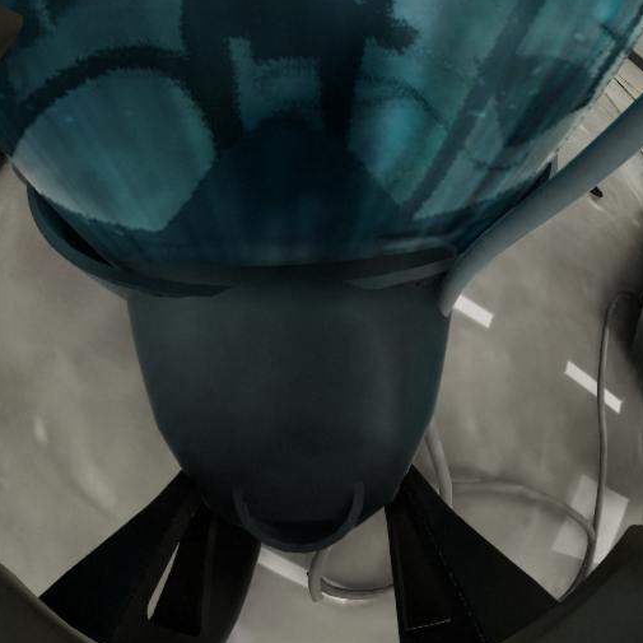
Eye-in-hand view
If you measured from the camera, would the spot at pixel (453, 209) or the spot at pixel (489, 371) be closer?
the spot at pixel (453, 209)
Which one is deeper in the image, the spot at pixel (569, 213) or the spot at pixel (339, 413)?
the spot at pixel (569, 213)
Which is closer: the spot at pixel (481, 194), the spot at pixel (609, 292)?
the spot at pixel (481, 194)
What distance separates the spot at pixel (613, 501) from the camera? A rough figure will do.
about 14 cm
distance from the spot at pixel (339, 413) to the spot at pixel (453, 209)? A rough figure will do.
about 6 cm
